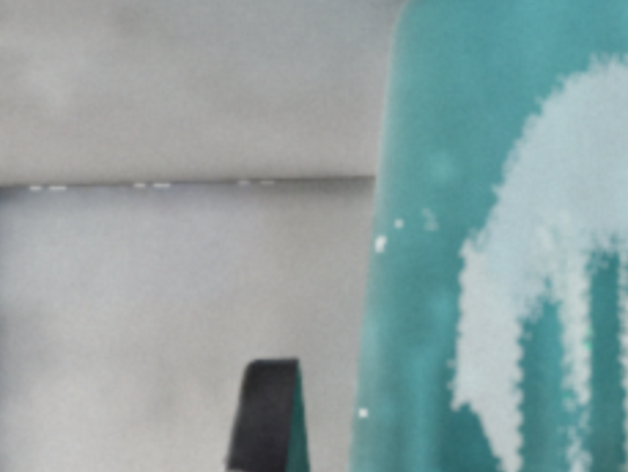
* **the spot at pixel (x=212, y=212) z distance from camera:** 324 mm
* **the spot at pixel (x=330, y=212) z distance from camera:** 322 mm
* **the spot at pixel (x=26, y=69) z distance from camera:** 227 mm
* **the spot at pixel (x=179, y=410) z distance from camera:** 316 mm
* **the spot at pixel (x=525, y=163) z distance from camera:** 156 mm
